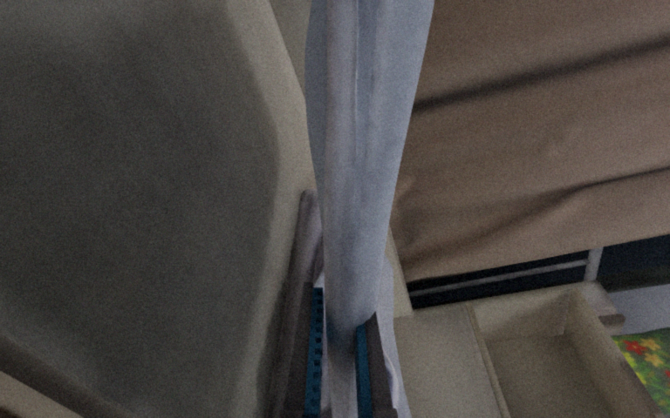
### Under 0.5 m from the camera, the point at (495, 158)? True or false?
False.

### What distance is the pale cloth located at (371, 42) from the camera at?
About 0.063 m.

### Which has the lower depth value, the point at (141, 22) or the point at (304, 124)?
The point at (141, 22).

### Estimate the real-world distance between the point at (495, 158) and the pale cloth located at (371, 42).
About 0.900 m.

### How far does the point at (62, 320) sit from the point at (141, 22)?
About 0.195 m.

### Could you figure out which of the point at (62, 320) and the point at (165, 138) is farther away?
The point at (165, 138).

